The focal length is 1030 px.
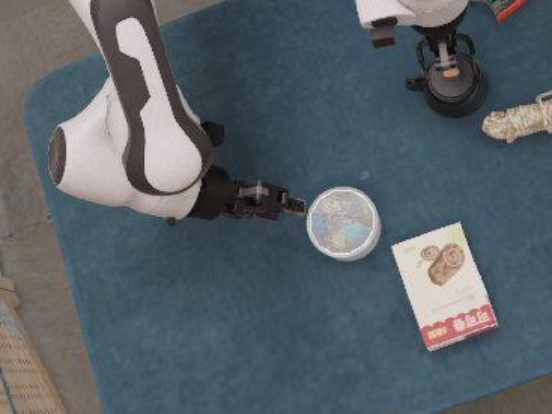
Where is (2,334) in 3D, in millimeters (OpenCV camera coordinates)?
(-588, 275, 2233)

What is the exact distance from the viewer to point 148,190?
114.5cm

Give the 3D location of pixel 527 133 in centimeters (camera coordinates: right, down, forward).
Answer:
(35.5, -10.4, 144.7)

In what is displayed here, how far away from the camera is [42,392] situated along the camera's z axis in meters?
2.244

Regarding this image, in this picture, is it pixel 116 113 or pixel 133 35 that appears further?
pixel 116 113

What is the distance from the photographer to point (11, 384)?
212.4cm

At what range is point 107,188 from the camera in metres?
1.217

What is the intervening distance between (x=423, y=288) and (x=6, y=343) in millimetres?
1140

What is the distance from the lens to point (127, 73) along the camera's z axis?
106.2 centimetres

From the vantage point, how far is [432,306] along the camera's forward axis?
1.406m

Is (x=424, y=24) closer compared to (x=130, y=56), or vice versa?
(x=130, y=56)

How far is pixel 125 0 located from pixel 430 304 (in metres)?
0.623

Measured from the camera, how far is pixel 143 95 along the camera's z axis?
107.9 cm

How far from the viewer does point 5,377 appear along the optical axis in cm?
211.9

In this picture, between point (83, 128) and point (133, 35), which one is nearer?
point (133, 35)

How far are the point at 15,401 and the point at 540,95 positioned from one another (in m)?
1.231

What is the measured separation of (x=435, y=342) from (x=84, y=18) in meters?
0.653
